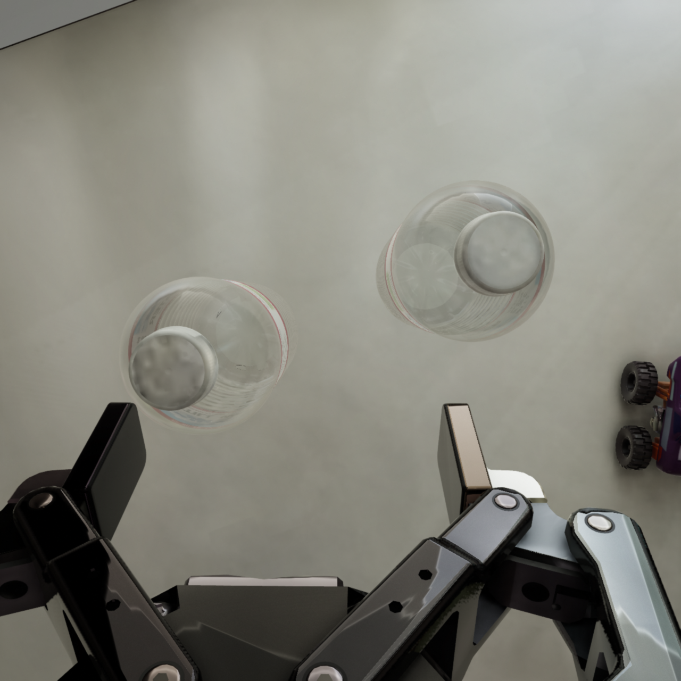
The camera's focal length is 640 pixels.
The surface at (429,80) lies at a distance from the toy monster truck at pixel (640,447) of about 256 millimetres.
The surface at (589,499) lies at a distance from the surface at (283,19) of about 357 millimetres.
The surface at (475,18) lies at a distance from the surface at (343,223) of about 147 millimetres.
